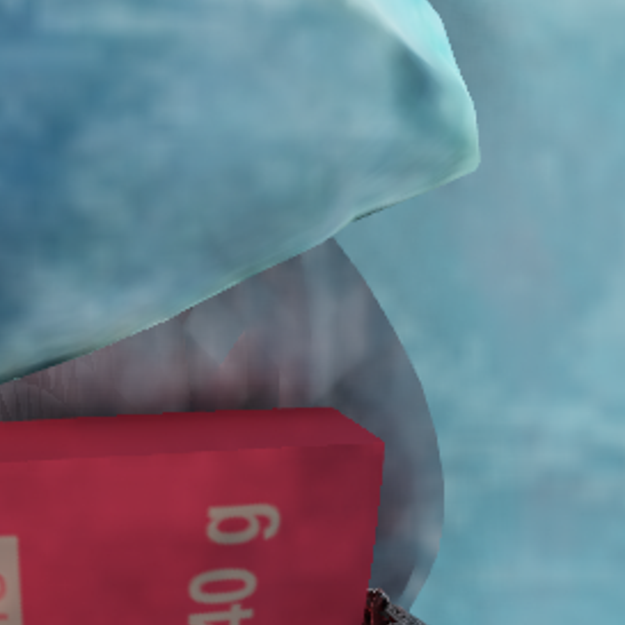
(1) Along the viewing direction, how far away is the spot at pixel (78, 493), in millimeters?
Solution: 62 mm.
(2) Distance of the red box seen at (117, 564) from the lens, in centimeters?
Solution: 6.3 cm.
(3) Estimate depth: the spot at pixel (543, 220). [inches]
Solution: 3.5 in.
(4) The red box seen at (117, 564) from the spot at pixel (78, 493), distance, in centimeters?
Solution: 1.1 cm.
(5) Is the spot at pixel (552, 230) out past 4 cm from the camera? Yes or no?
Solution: Yes.
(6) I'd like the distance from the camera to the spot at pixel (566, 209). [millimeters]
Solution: 82 mm.
